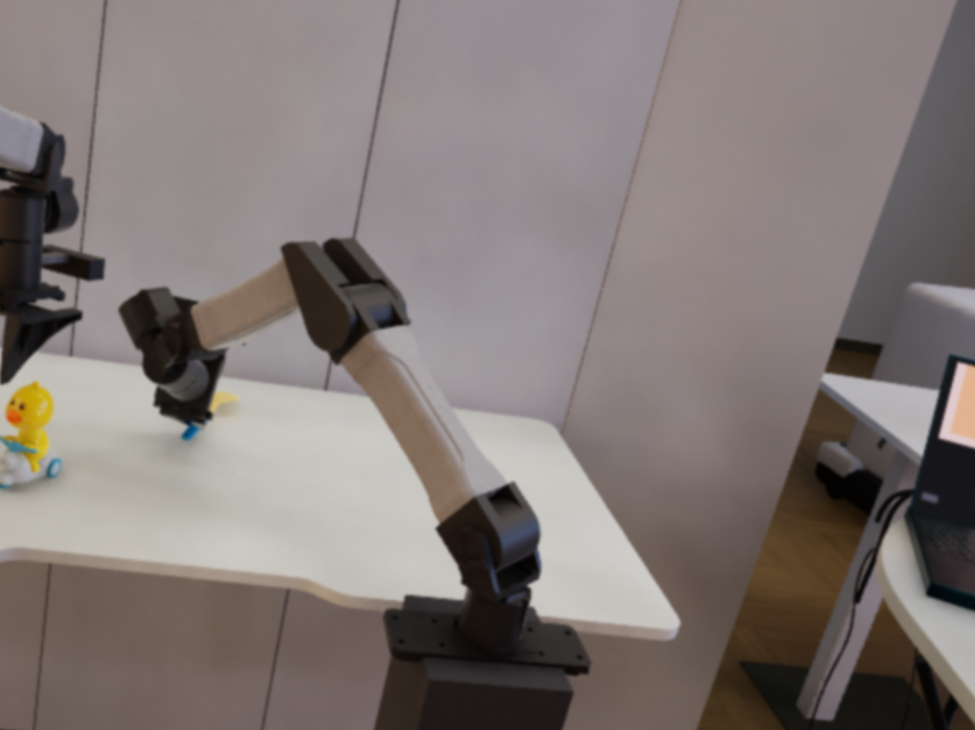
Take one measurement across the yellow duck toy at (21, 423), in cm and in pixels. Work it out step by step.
True size ≈ 11.0 cm
Edges: (17, 389), (28, 481)
Size in the image = sqrt((28 - 17)^2 + (481 - 389)^2) = 93 px
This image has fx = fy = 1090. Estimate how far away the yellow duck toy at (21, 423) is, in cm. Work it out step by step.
Depth = focal length * true size / size in the image = 1090 * 11.0 / 93 = 128.9 cm
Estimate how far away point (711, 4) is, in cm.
158.1
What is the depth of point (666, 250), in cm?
170.2
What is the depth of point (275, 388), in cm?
172.2
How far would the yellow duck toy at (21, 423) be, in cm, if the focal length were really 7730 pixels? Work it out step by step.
Depth = focal length * true size / size in the image = 7730 * 11.0 / 93 = 914.3 cm
